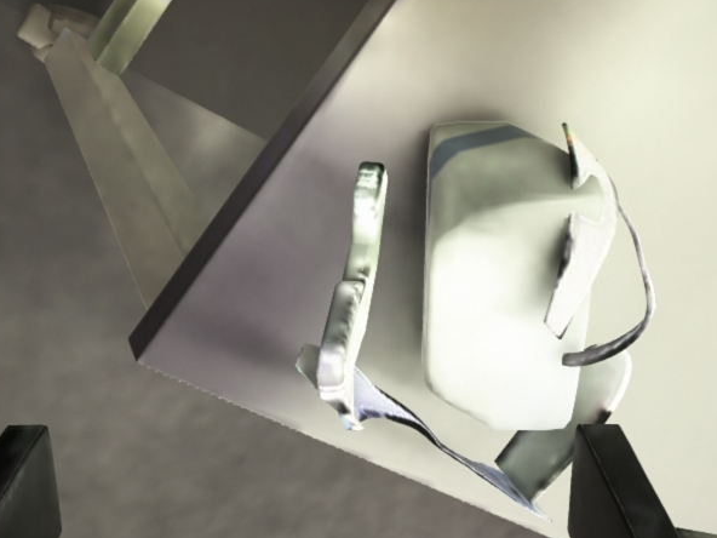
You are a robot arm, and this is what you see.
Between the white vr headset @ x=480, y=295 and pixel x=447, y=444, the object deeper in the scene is pixel x=447, y=444.
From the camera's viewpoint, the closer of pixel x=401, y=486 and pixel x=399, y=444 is pixel x=399, y=444.
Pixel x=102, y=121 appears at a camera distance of 792 mm.
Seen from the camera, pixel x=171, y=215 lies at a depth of 620 mm.
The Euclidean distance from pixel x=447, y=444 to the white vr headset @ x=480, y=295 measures 192 mm.
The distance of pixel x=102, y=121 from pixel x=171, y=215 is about 216 mm.
